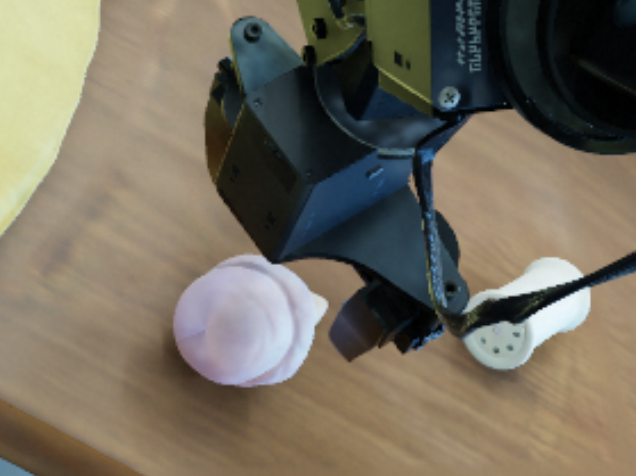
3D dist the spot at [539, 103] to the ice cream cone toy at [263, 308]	0.239 m.
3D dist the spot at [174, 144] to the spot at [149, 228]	0.047 m.
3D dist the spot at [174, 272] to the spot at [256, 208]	0.138 m.
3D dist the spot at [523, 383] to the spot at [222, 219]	0.137 m.
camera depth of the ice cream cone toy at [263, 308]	0.533 m.
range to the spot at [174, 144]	0.622 m.
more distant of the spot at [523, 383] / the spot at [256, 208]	The spot at [523, 383].
